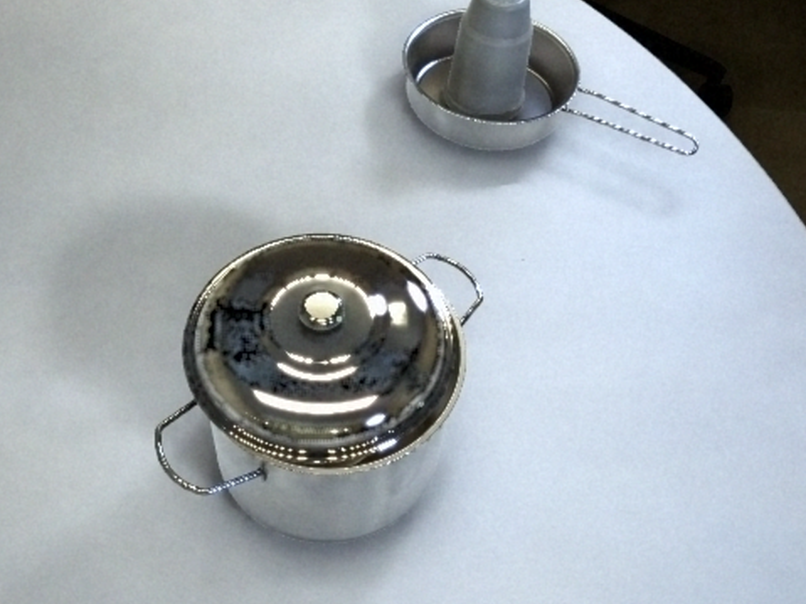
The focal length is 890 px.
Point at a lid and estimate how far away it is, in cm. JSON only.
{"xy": [352, 352], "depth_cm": 29.5}
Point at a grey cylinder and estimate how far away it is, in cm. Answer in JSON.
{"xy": [482, 37], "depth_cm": 45.4}
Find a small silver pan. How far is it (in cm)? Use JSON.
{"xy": [546, 108], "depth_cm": 50.7}
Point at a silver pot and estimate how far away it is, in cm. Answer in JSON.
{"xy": [305, 502], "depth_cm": 30.2}
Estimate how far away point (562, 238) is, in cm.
44.5
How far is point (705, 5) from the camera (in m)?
1.882
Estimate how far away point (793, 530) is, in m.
0.356
